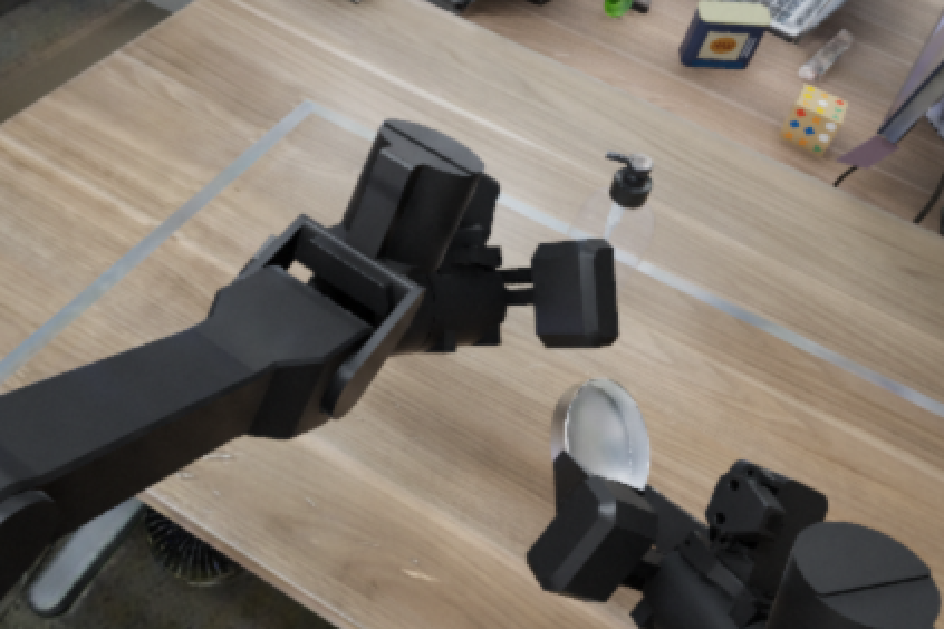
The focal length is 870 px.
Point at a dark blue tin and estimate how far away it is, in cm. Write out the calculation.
Location: (715, 43)
Endpoints: (685, 32), (760, 37)
Size in the image = √((760 − 685)² + (37 − 32)²) = 75 px
Real size ≈ 10.2 cm
Distance = focal length × real size / size in the image = 870 × 10.2 / 75 = 118.3 cm
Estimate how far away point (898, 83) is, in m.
1.273
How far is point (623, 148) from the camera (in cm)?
101.4
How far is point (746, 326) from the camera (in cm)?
86.5
